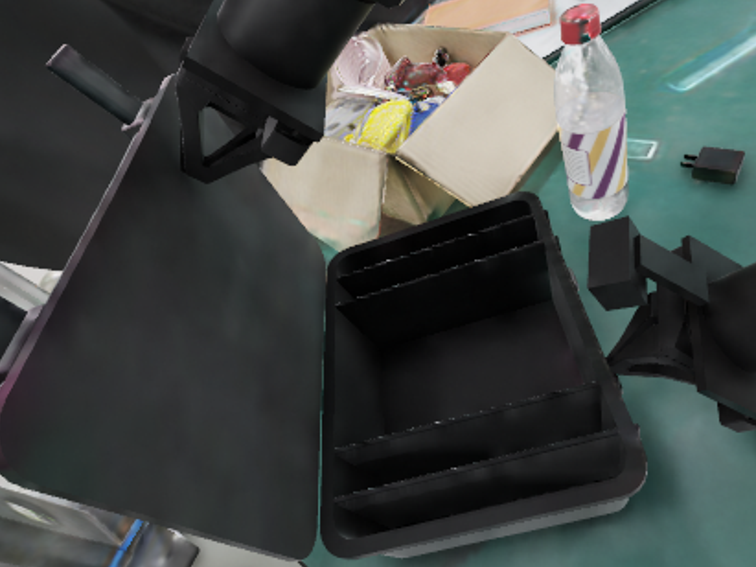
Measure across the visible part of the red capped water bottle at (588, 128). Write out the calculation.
Actual span ≈ 5.9 cm
Edge pixels: (559, 133), (625, 124)
Apparent span = √((625 − 559)² + (133 − 124)²) = 67 px
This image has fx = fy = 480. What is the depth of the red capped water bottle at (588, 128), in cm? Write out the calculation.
Depth = focal length × actual span / apparent span = 480 × 5.9 / 67 = 42.3 cm
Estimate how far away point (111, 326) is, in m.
0.21
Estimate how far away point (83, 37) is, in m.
0.65
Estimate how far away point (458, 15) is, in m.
0.86
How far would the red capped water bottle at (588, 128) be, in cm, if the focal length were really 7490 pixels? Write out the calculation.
Depth = focal length × actual span / apparent span = 7490 × 5.9 / 67 = 659.6 cm
